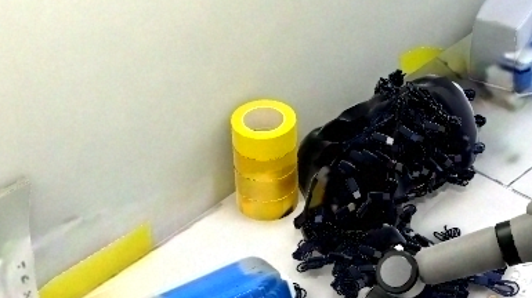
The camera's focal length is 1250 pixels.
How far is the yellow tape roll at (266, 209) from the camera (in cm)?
235.7
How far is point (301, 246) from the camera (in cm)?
224.0
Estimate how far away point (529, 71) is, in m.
2.577
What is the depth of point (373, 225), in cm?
225.3
